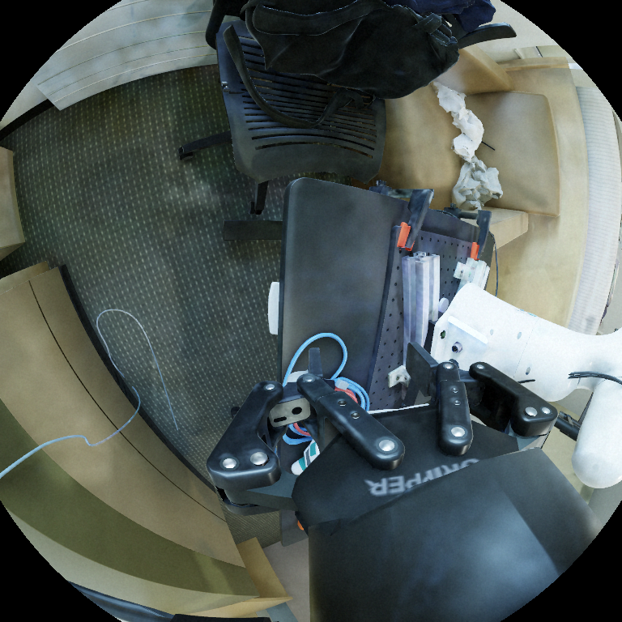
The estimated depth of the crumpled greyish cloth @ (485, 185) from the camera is 0.73 m.
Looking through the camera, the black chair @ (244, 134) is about 0.41 m away.
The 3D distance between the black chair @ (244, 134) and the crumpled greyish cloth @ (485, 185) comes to 0.89 m.
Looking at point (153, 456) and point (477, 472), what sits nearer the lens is point (477, 472).
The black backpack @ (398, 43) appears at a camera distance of 0.27 m.
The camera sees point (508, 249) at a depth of 1.07 m.
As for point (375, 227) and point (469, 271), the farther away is point (469, 271).
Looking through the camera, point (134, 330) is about 0.79 m away.
